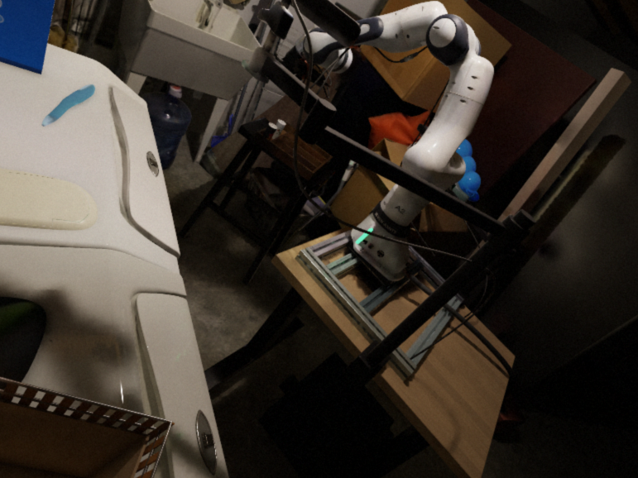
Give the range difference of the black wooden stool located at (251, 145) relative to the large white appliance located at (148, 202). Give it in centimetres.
90

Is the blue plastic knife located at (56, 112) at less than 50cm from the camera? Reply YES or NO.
NO

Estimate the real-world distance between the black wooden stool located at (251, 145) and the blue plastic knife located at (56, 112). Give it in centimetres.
97

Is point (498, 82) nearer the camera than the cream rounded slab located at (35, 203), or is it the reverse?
cream rounded slab located at (35, 203)

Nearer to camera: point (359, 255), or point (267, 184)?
point (359, 255)

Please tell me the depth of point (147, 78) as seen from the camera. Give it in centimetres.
244

